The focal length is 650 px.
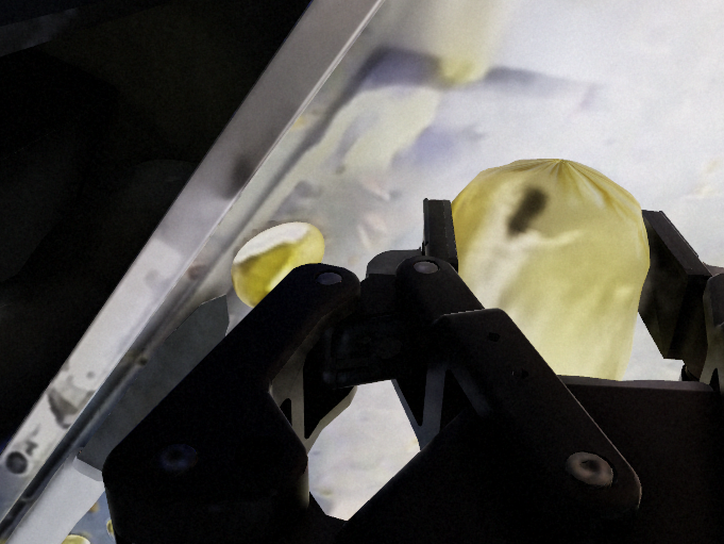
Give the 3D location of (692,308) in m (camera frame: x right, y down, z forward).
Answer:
(0.069, 0.008, 0.129)

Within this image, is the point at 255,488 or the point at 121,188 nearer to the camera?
the point at 255,488

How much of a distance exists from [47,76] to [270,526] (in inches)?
44.11

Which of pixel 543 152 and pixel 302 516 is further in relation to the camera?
pixel 543 152

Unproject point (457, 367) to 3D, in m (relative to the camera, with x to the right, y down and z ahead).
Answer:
(0.014, 0.014, 0.096)

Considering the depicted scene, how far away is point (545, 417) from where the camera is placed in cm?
8.1

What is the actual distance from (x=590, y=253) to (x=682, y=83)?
0.147 metres

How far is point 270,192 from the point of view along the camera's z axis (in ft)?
0.919

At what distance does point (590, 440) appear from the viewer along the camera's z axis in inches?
3.07

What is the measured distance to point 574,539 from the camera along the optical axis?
7.2 centimetres

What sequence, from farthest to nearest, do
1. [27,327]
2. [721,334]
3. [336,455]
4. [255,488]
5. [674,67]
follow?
[27,327] > [336,455] > [674,67] > [721,334] > [255,488]

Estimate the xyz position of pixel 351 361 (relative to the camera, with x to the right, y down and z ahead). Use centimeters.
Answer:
(-0.2, 1.7, 12.2)

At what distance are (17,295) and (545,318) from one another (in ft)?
2.410

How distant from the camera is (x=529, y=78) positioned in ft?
0.802

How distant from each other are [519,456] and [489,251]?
6.7 cm

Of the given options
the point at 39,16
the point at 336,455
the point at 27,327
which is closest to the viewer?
the point at 336,455

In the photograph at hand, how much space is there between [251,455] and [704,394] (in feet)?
0.221

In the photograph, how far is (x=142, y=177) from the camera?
1.005 meters

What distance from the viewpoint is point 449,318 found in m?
0.101

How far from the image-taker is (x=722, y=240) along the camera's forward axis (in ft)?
0.883

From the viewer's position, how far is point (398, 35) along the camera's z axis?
0.795ft

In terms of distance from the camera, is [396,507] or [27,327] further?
[27,327]

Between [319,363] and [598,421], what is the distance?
0.171 ft
